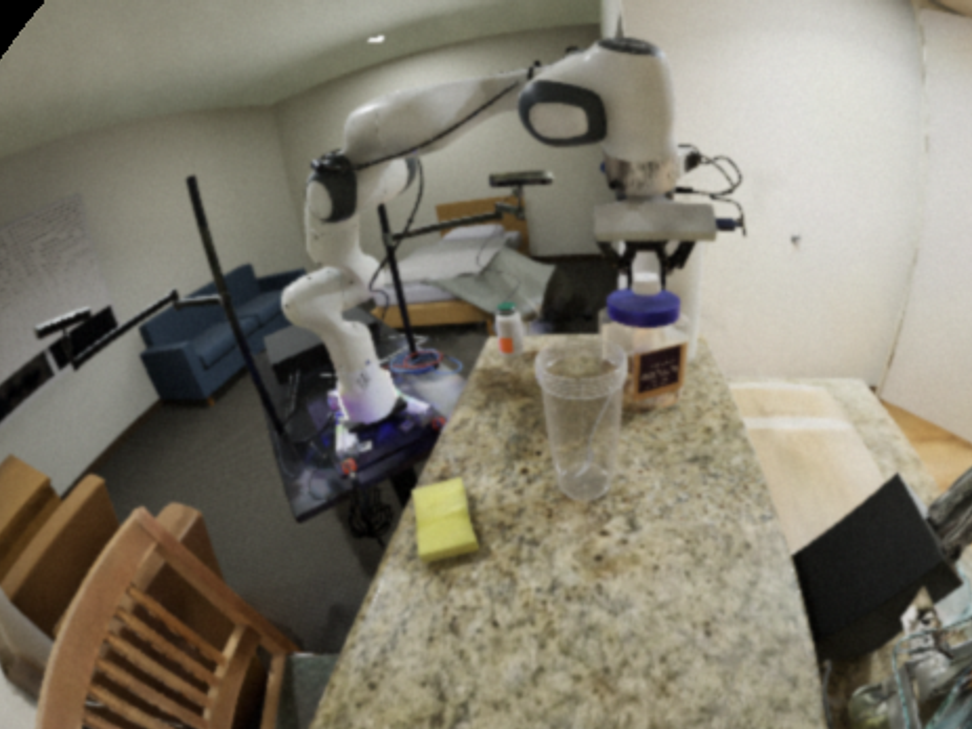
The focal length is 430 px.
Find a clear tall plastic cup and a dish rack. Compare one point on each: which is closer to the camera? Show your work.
Clear tall plastic cup: pixel (578, 438), depth ≈ 45.8 cm
Dish rack: pixel (926, 637), depth ≈ 25.0 cm
Depths: 25.0 < 45.8
Closer to the camera: dish rack
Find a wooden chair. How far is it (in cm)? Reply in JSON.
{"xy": [305, 688], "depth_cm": 61.0}
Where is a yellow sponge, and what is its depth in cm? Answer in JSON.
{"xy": [435, 503], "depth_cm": 53.0}
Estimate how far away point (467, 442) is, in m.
0.66
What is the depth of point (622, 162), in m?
0.41
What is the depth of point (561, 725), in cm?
29.9
